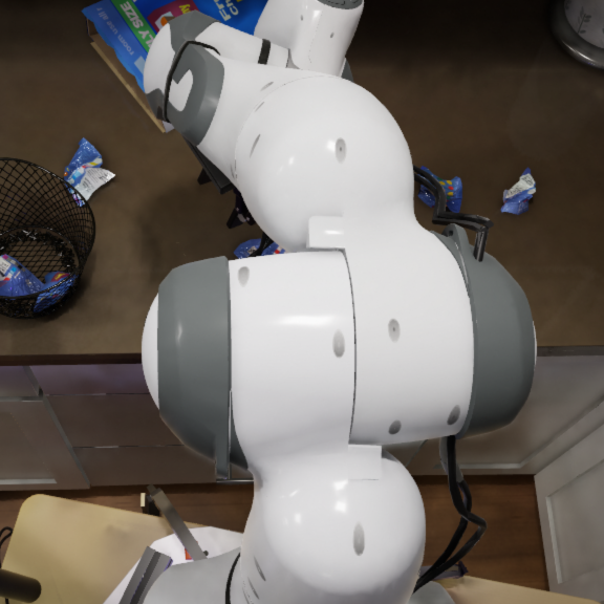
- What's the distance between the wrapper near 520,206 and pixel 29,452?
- 0.9 m
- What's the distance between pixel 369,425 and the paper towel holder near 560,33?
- 1.1 m
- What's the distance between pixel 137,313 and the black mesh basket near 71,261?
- 0.1 m
